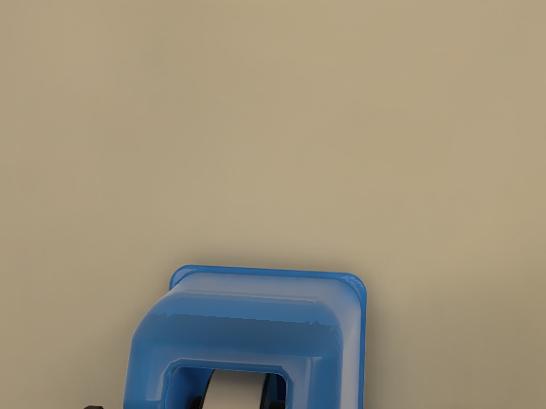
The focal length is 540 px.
- depth offset point x=458, y=311 relative to point x=210, y=288 (cm): 2.3
- estimated depth of point x=150, y=163 (cm): 15.7
- straight-line distance point x=210, y=288 to point x=458, y=311 (cm): 6.9
- camera depth of point x=406, y=183 (cm): 14.9
- lens-to-point x=422, y=106 distance (cm): 15.2
